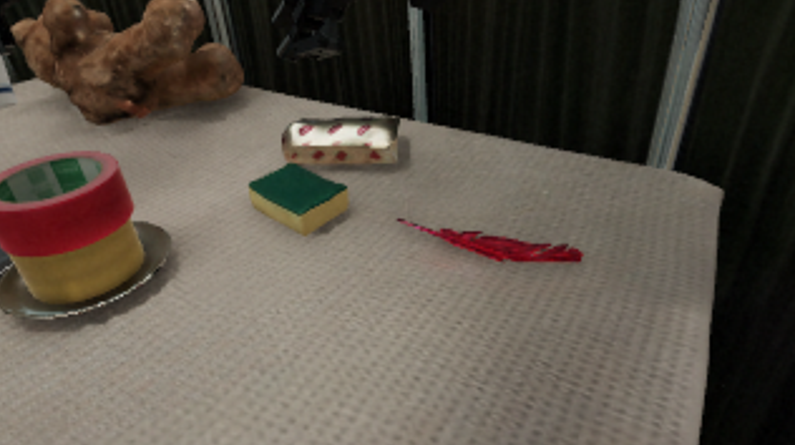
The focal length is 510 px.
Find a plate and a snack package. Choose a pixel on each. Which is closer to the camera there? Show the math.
Plate: pixel (159, 242), depth ≈ 50.1 cm
Snack package: pixel (333, 134), depth ≈ 63.1 cm
Comparison: 50.1 < 63.1
Closer: plate
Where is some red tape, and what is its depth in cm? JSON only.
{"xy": [44, 204], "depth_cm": 38.8}
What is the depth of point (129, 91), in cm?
74.9
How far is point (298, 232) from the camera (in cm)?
51.9
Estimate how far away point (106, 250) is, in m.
0.435
